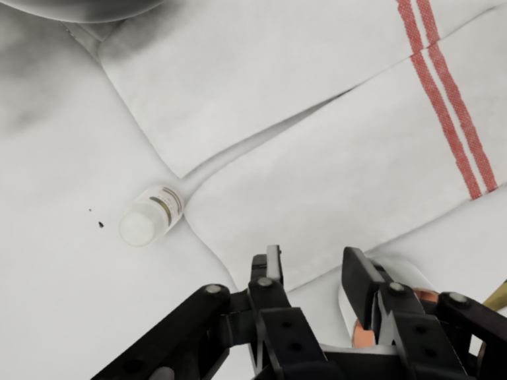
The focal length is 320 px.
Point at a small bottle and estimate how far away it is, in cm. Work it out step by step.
Position in the image: (163, 195)
Opposite edges: (147, 189), (177, 220)
Span in pixels = sqrt((177 - 147)^2 + (220 - 189)^2) = 43 px
Physical span: about 4.0 cm
Distance from the camera = focal length * physical span / span in pixels = 320 * 4.0 / 43 = 29.8 cm
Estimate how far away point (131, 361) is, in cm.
8.0
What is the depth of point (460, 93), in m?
0.278
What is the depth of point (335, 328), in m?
0.348
